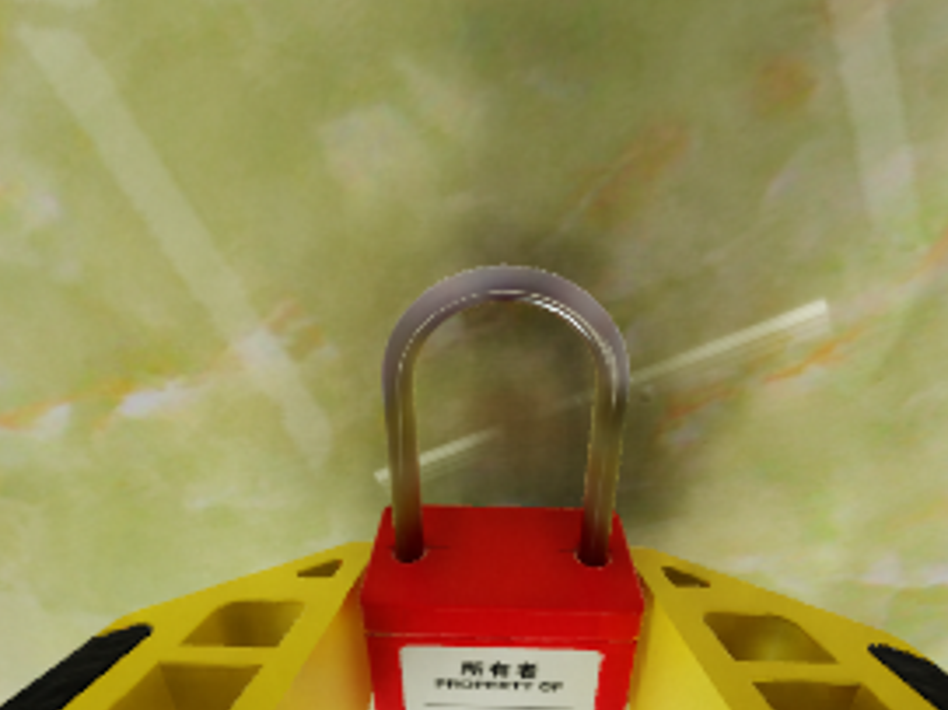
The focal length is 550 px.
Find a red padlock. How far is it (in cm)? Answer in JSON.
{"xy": [519, 683], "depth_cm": 7.8}
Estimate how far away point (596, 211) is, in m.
0.078
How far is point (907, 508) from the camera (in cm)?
9.6
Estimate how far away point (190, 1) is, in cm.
7.0
